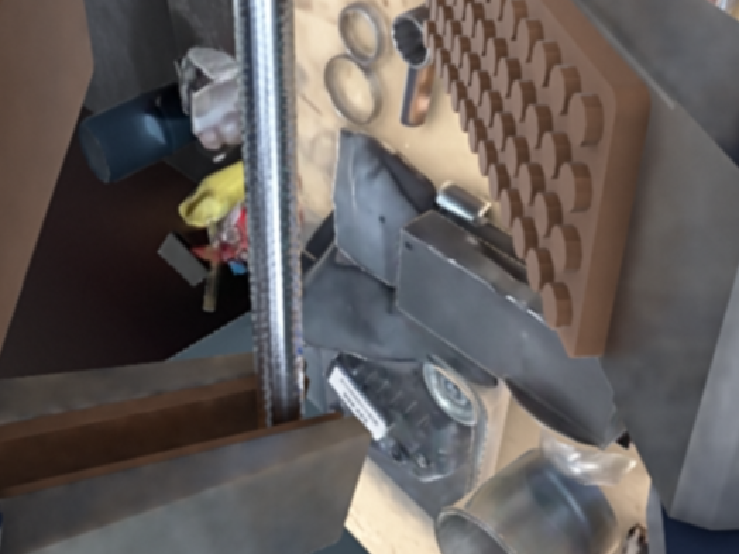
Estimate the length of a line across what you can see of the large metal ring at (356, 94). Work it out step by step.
Physical size ~ 4.5 cm
Endpoints: (336, 55), (370, 122)
Size in the image = sqrt((370 - 336)**2 + (122 - 55)**2) = 75 px
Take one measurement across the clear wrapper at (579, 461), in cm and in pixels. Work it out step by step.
Physical size ~ 4.6 cm
Endpoints: (538, 447), (623, 476)
Size in the image = sqrt((623 - 538)**2 + (476 - 447)**2) = 90 px
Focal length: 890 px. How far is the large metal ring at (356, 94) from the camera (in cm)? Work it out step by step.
Distance from the camera = focal length * physical size / size in the image = 890 * 4.5 / 75 = 53.4 cm
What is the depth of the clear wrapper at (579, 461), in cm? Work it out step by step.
Distance from the camera = focal length * physical size / size in the image = 890 * 4.6 / 90 = 45.5 cm
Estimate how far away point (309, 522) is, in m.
0.133
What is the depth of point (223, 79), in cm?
202.5
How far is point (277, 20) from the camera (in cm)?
10.1
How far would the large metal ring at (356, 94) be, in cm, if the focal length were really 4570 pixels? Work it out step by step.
Distance from the camera = focal length * physical size / size in the image = 4570 * 4.5 / 75 = 274.2 cm
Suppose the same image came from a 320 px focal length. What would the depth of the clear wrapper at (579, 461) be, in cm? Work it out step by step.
Distance from the camera = focal length * physical size / size in the image = 320 * 4.6 / 90 = 16.4 cm
